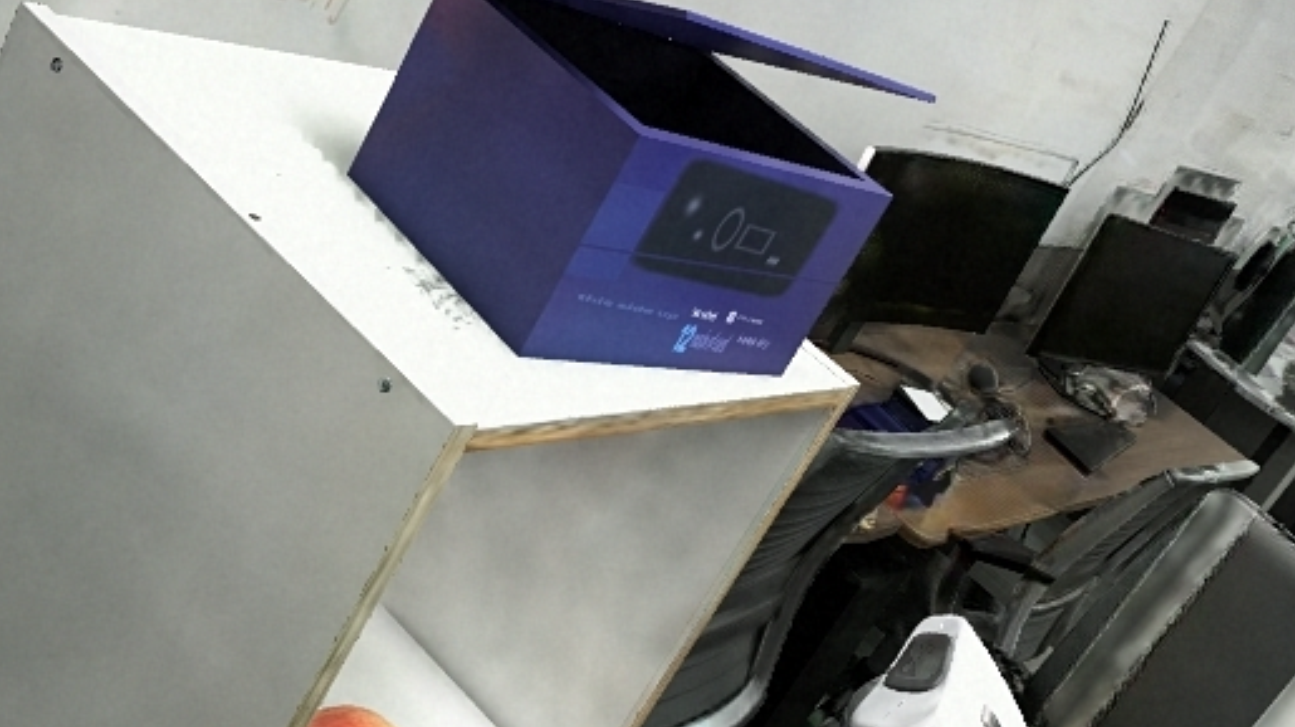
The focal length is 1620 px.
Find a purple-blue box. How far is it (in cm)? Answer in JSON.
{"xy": [572, 220], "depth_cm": 62.5}
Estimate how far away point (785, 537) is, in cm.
206.6
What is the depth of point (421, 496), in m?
0.575
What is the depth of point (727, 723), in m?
2.256
